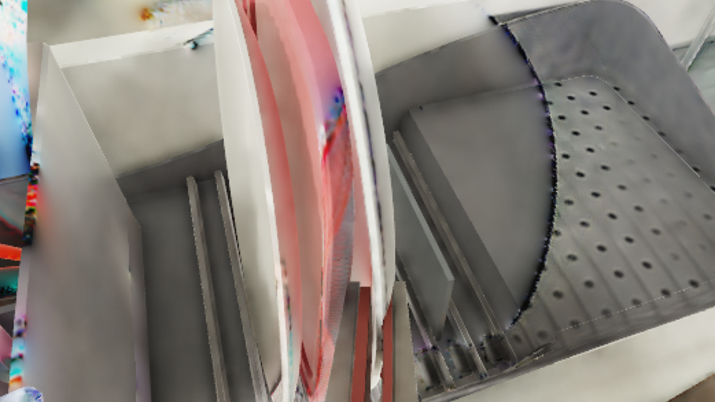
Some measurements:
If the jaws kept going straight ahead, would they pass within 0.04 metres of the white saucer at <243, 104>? no
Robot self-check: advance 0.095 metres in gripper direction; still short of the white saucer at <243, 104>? yes
